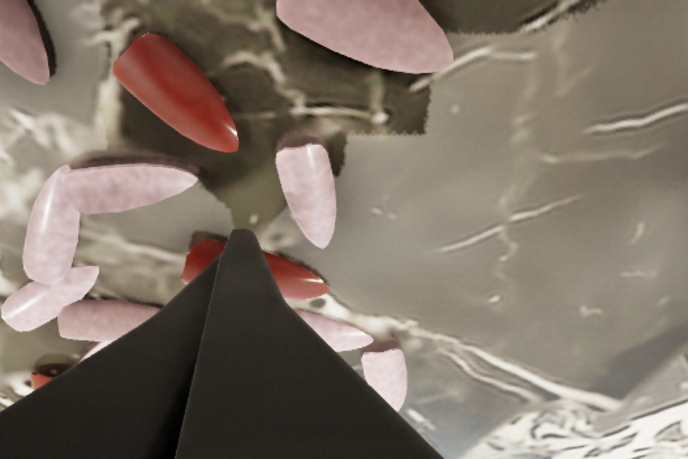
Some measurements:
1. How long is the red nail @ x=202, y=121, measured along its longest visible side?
Looks like 0.8 in.
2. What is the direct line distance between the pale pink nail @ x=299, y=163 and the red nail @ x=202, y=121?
My estimate is 0.6 in.
